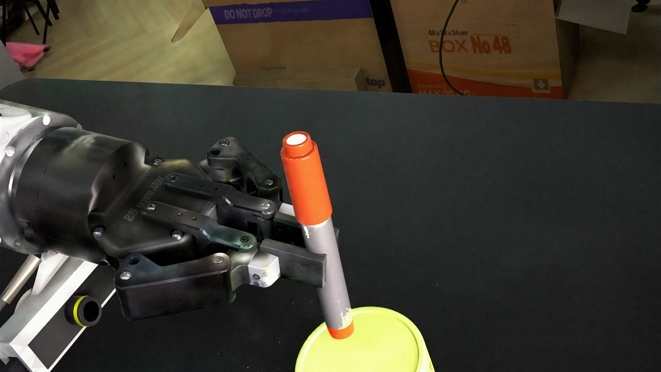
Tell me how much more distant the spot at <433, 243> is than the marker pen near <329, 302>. Close to 22.8 cm.
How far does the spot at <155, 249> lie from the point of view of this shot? Depth: 38.1 cm.
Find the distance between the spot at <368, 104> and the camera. Roughly 81.1 cm.
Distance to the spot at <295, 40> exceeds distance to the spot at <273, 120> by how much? The spot at <295, 40> is 116.2 cm farther back.
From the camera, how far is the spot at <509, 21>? 171.5 cm from the camera.
